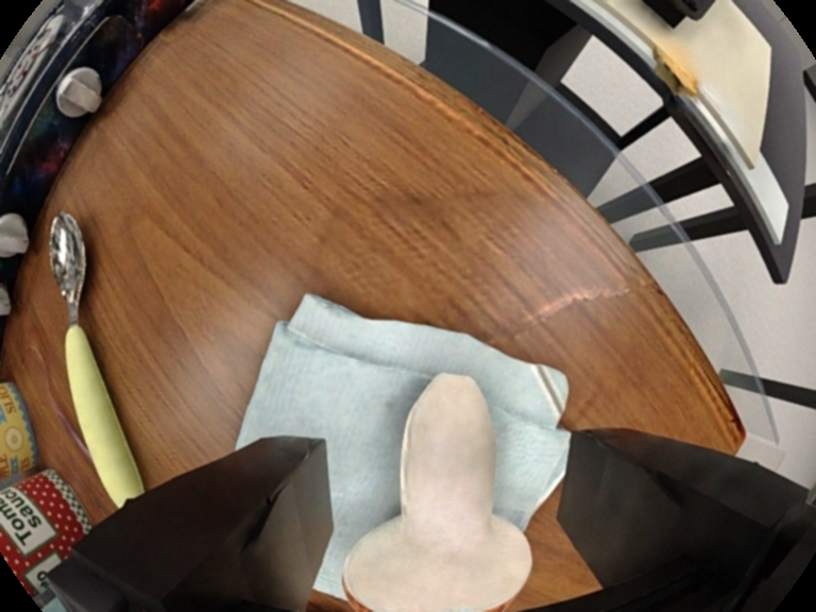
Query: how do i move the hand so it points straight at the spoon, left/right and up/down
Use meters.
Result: Shift it 0.139 m to the left and 0.023 m down.
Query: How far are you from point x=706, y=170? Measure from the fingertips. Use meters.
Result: Distance is 0.345 m.
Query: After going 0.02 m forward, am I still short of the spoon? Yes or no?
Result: Yes
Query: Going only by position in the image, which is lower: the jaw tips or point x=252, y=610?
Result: In the image, point x=252, y=610 appears lower than the jaw tips.
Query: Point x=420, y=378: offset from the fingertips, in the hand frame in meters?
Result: Travel 0.005 m to the left, 0.016 m up and 0.035 m forward.
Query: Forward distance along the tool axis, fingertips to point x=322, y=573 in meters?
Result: Looks like 0.037 m.
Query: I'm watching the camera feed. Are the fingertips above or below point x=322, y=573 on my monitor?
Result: The fingertips appear above point x=322, y=573 in the image.
